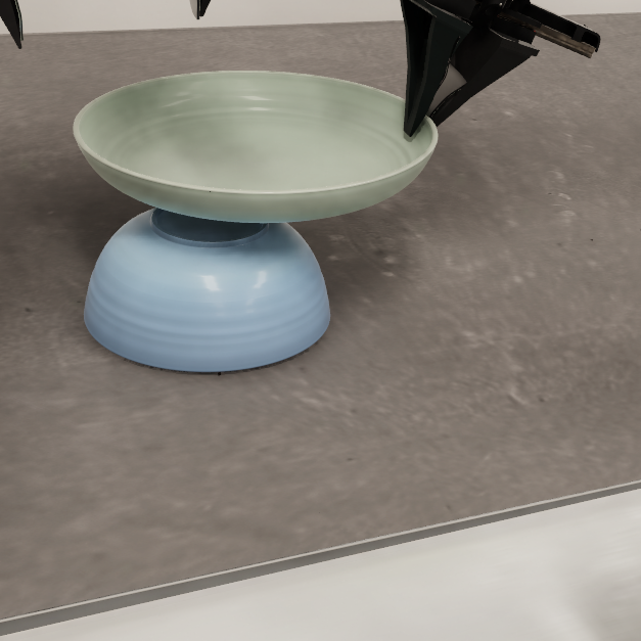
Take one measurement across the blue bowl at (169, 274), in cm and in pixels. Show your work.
True size ≈ 12.7 cm
Edges: (90, 280), (328, 308)
Size in the image = √((328 − 90)² + (308 − 280)²) = 240 px
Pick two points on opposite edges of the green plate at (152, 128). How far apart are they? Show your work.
True size ≈ 19.4 cm
Edges: (78, 146), (435, 146)
Size in the image = 435 − 78 = 357 px
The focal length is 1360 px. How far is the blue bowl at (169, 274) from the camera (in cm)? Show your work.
Distance from the camera = focal length × true size ÷ size in the image = 1360 × 12.7 ÷ 240 = 72.0 cm
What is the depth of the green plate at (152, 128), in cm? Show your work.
Distance from the camera = focal length × true size ÷ size in the image = 1360 × 19.4 ÷ 357 = 73.9 cm
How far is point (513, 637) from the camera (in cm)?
53.9
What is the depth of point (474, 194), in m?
0.957
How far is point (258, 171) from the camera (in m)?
0.753
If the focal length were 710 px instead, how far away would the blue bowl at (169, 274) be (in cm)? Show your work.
Distance from the camera = focal length × true size ÷ size in the image = 710 × 12.7 ÷ 240 = 37.6 cm
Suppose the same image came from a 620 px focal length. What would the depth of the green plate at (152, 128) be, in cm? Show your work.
Distance from the camera = focal length × true size ÷ size in the image = 620 × 19.4 ÷ 357 = 33.7 cm
